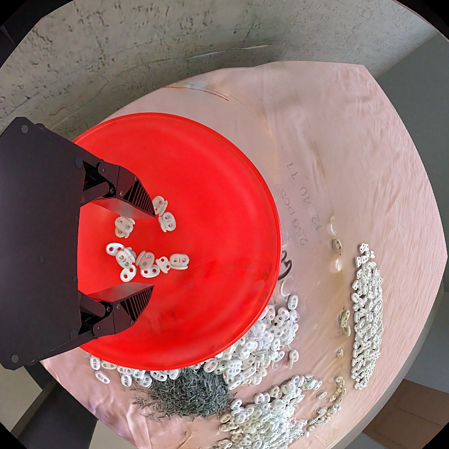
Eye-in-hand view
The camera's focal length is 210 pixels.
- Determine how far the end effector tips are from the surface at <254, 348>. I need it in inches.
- The gap is 7.3 in.
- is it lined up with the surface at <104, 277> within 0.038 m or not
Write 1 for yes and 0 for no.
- 0
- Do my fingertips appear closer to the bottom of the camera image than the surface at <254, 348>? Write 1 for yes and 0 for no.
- 0.
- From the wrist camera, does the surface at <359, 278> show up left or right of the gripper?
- I'd say right.
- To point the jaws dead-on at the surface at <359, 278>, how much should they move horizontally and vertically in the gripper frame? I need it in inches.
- Shift 12.1 in to the right and 2.3 in down.
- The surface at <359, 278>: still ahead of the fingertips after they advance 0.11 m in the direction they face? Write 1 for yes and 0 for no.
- 1
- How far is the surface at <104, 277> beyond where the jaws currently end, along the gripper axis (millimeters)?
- Approx. 25 mm.
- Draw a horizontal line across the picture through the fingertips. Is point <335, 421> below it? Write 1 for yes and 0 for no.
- 1.
